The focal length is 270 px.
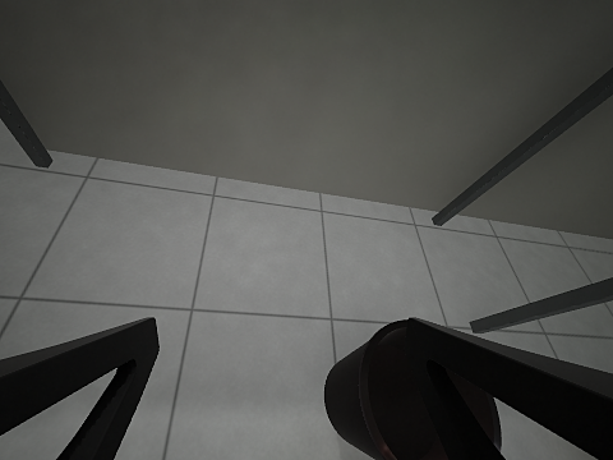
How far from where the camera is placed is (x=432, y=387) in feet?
0.274

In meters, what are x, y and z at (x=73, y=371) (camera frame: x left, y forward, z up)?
(0.052, 0.054, -0.031)

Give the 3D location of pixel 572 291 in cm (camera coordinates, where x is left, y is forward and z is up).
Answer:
(-62.3, 70.6, -15.0)

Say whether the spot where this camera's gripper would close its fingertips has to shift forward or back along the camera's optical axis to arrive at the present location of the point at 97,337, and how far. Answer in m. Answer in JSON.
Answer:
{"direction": "back", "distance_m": 0.033}

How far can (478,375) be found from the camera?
0.217 ft

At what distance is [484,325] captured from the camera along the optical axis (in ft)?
2.958

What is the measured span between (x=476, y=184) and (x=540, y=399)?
110.3 centimetres

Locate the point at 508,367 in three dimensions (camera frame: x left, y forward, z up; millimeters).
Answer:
(-40, 58, -28)

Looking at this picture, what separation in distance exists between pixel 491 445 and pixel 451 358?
0.86 inches

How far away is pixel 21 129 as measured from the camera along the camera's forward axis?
0.655 meters

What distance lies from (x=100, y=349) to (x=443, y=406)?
9.3 centimetres

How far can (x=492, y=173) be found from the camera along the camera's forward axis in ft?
3.110

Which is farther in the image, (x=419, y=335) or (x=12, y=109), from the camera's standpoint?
(x=12, y=109)

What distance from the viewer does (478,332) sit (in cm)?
93.2

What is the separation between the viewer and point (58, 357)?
0.050 m

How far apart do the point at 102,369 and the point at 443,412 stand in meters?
0.092

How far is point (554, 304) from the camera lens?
0.736 meters

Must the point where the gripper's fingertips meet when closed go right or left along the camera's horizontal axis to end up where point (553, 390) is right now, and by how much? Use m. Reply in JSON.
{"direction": "right", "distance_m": 0.052}

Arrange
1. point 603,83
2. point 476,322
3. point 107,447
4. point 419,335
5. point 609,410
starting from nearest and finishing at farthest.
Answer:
point 609,410, point 107,447, point 419,335, point 603,83, point 476,322

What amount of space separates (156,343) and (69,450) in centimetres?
3.3

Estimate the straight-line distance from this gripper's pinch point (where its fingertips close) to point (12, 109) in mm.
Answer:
984

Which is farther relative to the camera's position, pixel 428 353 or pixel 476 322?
pixel 476 322

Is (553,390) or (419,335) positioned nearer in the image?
(553,390)

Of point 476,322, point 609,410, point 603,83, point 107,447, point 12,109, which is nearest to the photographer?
point 609,410

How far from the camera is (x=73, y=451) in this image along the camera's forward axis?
61mm

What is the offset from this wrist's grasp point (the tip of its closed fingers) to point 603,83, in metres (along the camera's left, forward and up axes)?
(-0.699, 0.610, 0.381)
